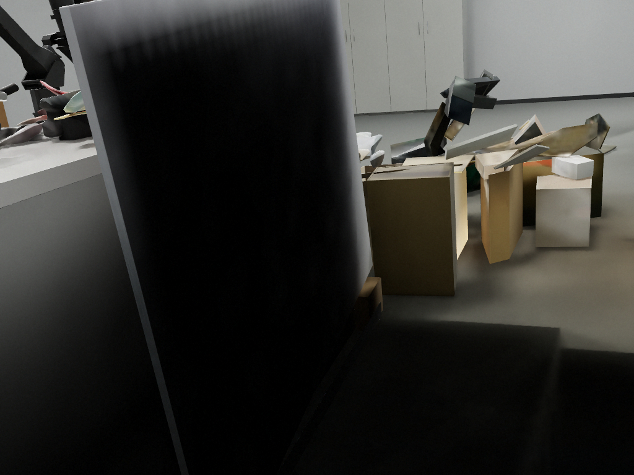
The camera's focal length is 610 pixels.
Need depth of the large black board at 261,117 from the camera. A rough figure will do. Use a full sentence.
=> The large black board at 261,117 has a depth from the camera of 130 centimetres.
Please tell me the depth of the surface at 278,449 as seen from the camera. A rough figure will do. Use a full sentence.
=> From the lens, the surface at 278,449 is about 140 centimetres away.
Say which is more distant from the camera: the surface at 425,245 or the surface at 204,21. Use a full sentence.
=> Comparing the surface at 425,245 with the surface at 204,21, the object at greater depth is the surface at 425,245.
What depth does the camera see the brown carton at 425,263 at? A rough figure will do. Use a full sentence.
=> In camera coordinates, the brown carton at 425,263 has a depth of 228 centimetres.
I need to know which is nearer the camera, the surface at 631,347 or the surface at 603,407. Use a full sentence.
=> Out of the surface at 631,347 and the surface at 603,407, closest to the camera is the surface at 603,407.
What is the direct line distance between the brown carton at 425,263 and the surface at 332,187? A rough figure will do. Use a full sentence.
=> The estimated distance from the surface at 332,187 to the brown carton at 425,263 is 66 centimetres.
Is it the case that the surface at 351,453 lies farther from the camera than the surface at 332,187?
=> no
